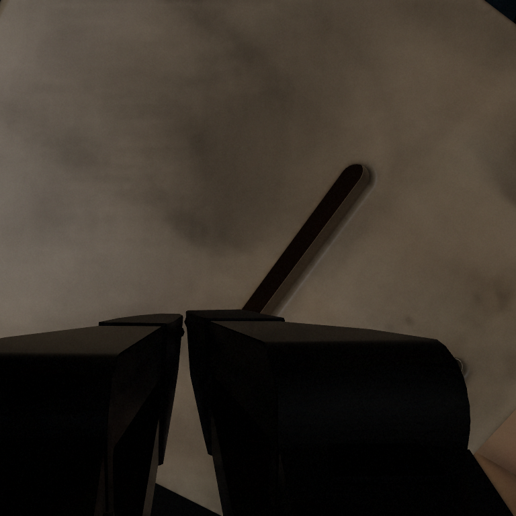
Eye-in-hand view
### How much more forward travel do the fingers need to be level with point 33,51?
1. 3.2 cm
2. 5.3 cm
1

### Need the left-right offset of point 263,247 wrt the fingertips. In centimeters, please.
2.0 cm right

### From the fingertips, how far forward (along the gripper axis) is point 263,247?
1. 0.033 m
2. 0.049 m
1

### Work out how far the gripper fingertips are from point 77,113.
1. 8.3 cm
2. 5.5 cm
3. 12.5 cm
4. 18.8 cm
2

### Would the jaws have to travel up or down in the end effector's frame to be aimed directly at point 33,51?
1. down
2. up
2

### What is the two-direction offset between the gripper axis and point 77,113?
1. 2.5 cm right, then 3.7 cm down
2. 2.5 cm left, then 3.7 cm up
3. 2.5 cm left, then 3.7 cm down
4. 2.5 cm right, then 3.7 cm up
2

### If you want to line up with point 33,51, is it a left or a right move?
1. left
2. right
1

